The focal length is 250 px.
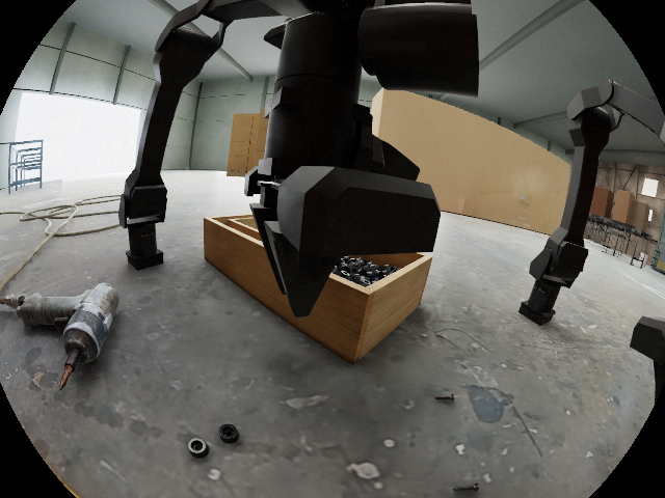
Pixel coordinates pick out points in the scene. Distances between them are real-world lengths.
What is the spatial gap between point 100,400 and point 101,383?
0.87 inches

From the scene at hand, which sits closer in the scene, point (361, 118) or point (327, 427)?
point (361, 118)

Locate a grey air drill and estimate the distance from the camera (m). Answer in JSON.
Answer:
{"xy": [102, 303], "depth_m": 0.182}

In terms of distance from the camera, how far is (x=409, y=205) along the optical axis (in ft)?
0.276

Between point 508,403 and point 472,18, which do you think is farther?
point 508,403

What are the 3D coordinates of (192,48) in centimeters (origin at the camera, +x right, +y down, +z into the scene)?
(-18.8, -27.0, 21.5)

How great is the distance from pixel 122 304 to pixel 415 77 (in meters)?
0.400

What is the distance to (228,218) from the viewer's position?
1.492 ft

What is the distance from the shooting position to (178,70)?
227 millimetres

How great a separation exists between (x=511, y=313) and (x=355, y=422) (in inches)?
14.94

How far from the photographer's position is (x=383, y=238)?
0.273 ft

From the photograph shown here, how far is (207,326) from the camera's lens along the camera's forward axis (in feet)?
0.846

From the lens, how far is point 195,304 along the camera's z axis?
296 mm

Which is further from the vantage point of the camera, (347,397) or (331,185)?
(347,397)

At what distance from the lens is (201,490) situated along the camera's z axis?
85 mm

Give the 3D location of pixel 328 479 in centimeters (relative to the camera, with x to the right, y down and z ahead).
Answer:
(-0.2, 15.5, 11.4)

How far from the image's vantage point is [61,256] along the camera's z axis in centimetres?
30.8

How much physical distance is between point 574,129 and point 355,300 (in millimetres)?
447
